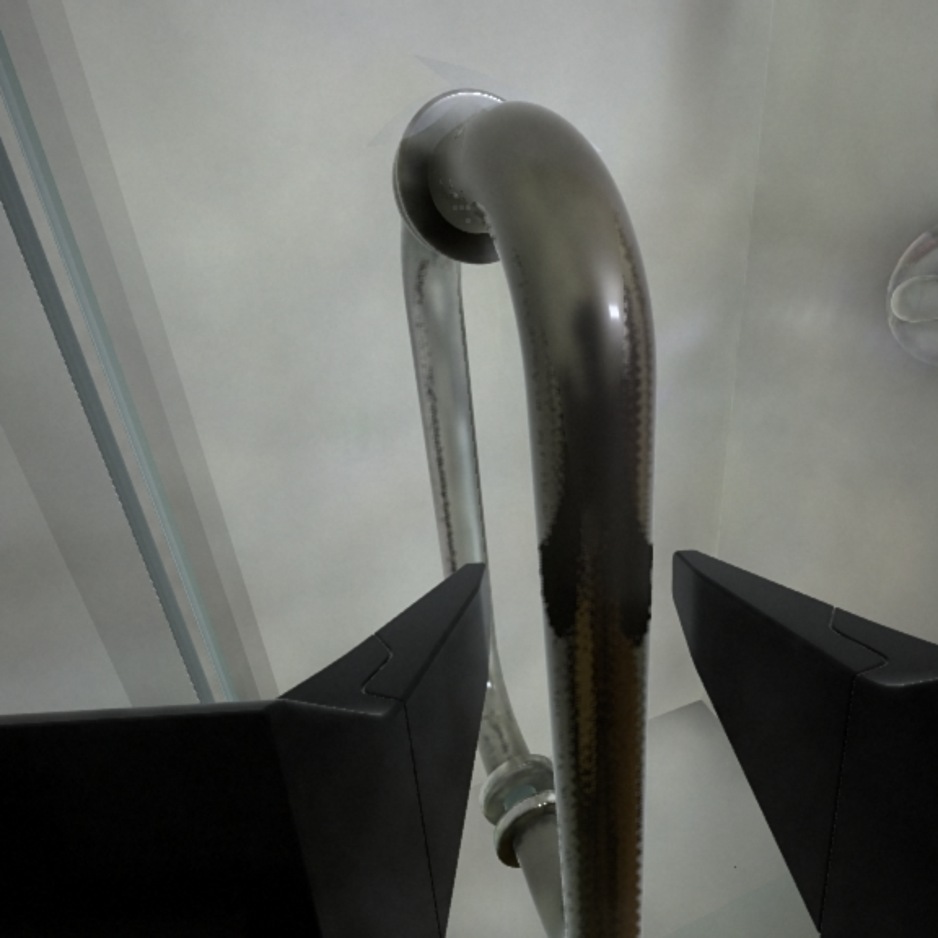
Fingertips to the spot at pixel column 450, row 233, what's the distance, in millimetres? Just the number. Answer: 75
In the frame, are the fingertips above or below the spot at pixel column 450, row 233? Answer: below
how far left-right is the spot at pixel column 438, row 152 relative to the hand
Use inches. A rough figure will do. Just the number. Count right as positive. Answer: -1
